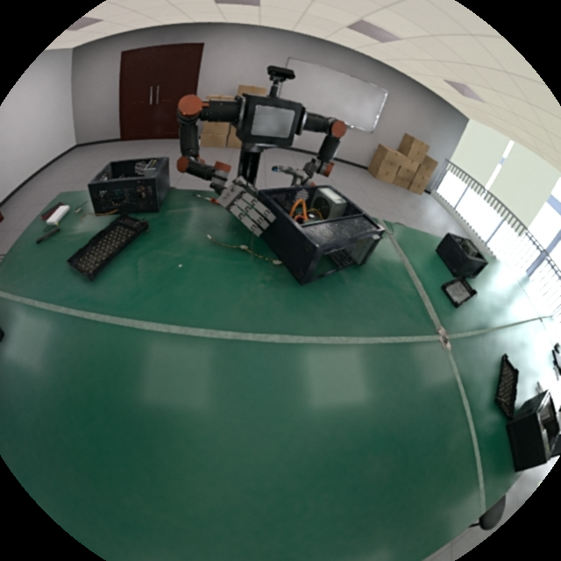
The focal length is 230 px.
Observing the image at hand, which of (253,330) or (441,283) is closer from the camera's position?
(253,330)

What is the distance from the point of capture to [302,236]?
717 mm

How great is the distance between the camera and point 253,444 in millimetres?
440

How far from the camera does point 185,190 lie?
42.89 inches

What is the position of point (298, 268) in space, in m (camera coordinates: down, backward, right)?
(-0.041, -0.790, 0.063)

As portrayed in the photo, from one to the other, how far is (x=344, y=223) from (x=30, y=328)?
1.239 m

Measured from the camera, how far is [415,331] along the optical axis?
0.778 metres

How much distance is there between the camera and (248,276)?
0.786m

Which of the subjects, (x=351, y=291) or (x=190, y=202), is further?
(x=190, y=202)

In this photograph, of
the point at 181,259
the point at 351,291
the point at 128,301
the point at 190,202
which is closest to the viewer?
the point at 128,301

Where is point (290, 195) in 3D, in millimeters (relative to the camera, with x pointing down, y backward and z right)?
(-379, -971, 45)

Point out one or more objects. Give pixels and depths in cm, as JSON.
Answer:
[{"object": "dark computer case", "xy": [283, 235], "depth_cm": 80.5}]

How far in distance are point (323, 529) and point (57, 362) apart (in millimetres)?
842

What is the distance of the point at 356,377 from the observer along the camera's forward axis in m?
0.613

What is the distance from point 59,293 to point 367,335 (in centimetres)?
111.3

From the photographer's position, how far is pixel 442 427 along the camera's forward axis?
1.705 feet

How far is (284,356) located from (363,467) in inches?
15.59

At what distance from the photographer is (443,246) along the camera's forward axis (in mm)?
1218
